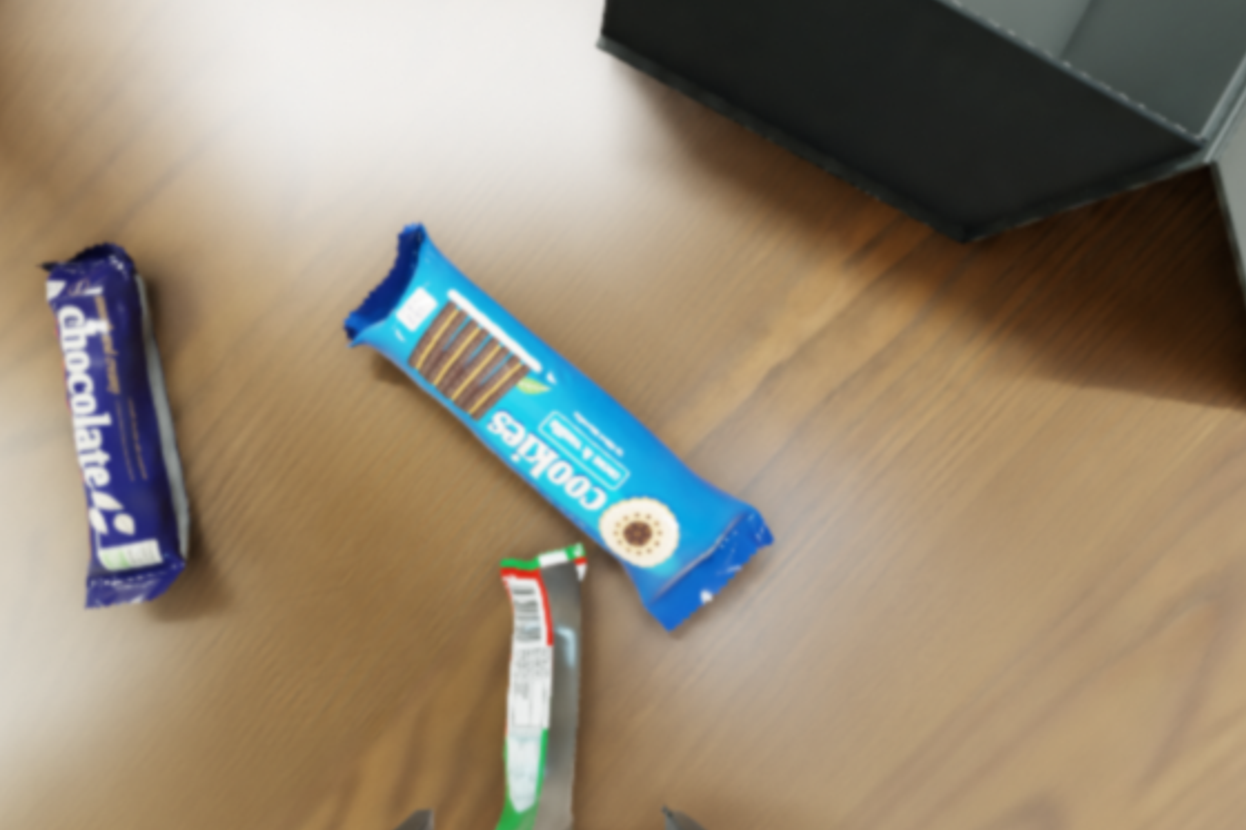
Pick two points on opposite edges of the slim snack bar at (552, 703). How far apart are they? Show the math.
True size ≈ 2.9 cm
Opposite edges: (507, 702), (578, 705)
Size in the image = √((578 - 507)² + (705 - 702)²) = 71 px
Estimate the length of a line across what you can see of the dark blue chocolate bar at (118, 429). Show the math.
True size ≈ 14.5 cm
Opposite edges: (92, 247), (143, 600)
Size in the image = √((143 - 92)² + (600 - 247)²) = 357 px
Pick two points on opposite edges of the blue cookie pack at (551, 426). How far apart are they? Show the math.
True size ≈ 17.8 cm
Opposite edges: (385, 278), (727, 584)
Size in the image = √((727 - 385)² + (584 - 278)²) = 459 px
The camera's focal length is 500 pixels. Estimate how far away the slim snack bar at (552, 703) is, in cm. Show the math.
Distance = focal length × true size / size in the image = 500 × 2.9 / 71 = 20.4 cm
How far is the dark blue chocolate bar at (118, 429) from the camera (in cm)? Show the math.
Distance = focal length × true size / size in the image = 500 × 14.5 / 357 = 20.3 cm
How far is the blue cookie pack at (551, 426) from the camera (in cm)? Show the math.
Distance = focal length × true size / size in the image = 500 × 17.8 / 459 = 19.4 cm
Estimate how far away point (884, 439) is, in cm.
22.1
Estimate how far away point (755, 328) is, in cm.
21.7
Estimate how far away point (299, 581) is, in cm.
22.3
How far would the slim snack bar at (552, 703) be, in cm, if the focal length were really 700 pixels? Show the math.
Distance = focal length × true size / size in the image = 700 × 2.9 / 71 = 28.6 cm
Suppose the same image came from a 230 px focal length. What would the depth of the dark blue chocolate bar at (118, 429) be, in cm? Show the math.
Distance = focal length × true size / size in the image = 230 × 14.5 / 357 = 9.3 cm
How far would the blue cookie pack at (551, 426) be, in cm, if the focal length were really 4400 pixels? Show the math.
Distance = focal length × true size / size in the image = 4400 × 17.8 / 459 = 170.6 cm
